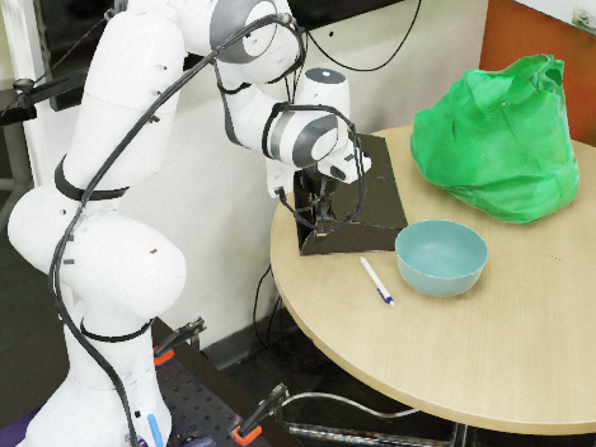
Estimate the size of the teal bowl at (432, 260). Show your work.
True span ≈ 17.1 cm
Edges: (396, 258), (487, 258)
Span in pixels = 487 - 396 = 91 px
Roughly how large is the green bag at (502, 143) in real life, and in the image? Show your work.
True span ≈ 32.3 cm
Edges: (411, 156), (569, 134)
Span in pixels = √((569 - 411)² + (156 - 134)²) = 160 px
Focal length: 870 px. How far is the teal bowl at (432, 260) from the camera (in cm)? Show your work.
Depth = focal length · true span / span in pixels = 870 · 17.1 / 91 = 163.5 cm
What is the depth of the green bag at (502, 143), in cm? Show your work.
Depth = focal length · true span / span in pixels = 870 · 32.3 / 160 = 175.6 cm
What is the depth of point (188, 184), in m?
2.034
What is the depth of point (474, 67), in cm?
251.5
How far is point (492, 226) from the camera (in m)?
1.777
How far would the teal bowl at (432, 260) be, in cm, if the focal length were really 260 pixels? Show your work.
Depth = focal length · true span / span in pixels = 260 · 17.1 / 91 = 48.9 cm
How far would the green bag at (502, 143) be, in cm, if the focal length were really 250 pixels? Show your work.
Depth = focal length · true span / span in pixels = 250 · 32.3 / 160 = 50.5 cm
